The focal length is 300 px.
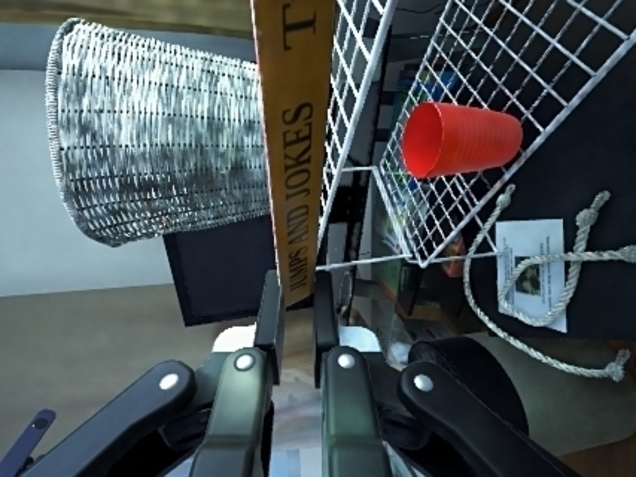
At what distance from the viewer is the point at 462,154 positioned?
29.5 centimetres

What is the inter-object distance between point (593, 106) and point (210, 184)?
1.731ft

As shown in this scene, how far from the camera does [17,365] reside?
136.8 cm

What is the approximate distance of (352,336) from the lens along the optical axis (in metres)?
0.093

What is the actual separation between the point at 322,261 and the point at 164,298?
2.650 feet

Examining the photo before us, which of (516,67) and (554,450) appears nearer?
(516,67)

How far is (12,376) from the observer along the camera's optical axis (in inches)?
53.09

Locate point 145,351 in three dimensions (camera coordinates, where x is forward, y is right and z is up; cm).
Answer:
(144.0, -85.5, -55.5)

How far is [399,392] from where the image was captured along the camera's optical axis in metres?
0.073

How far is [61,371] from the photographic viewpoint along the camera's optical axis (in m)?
1.369

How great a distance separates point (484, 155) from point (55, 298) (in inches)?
70.66

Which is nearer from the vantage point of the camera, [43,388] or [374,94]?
[374,94]

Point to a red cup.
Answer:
(438,125)

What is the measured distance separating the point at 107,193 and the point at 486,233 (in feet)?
2.122

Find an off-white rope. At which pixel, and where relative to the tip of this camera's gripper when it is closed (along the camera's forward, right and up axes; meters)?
(632, 251), offset (0.256, 0.391, 0.005)

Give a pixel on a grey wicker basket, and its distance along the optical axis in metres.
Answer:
(192,137), 0.331 metres

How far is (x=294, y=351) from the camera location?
1.493m

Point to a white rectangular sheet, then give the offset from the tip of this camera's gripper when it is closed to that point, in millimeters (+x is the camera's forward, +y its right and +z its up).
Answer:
(530, 239), offset (403, 373, 20)

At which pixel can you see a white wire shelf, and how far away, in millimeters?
(382,32), 189 millimeters

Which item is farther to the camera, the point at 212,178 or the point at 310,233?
the point at 212,178

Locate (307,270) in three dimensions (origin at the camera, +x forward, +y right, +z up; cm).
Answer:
(11.1, -0.4, -1.2)

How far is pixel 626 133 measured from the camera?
39.2cm
